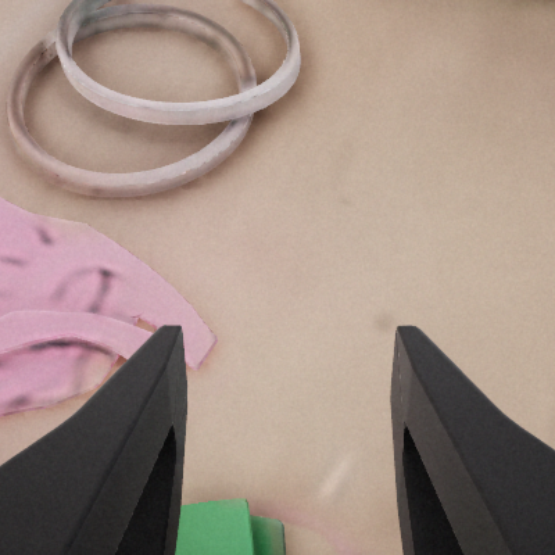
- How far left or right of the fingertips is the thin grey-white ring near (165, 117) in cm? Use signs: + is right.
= -4.0
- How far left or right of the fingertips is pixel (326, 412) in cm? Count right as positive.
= +1.0
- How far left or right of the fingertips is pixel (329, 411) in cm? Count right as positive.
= +1.1
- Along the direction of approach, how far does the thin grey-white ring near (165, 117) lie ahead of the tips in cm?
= 16.7
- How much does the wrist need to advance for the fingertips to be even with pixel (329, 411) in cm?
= 7.6
